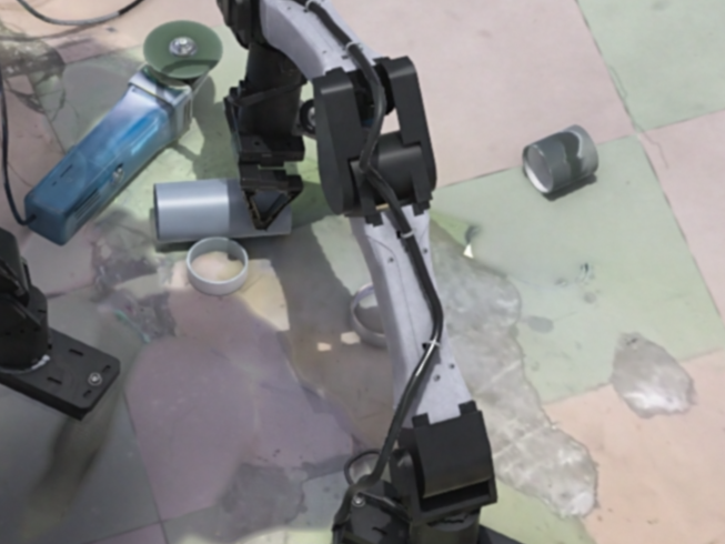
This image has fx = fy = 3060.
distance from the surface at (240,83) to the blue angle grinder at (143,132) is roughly 0.18 m
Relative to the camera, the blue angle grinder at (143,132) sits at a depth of 3.10 m.
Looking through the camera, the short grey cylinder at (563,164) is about 3.11 m away.
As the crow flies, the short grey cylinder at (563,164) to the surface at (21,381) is 0.60 m.
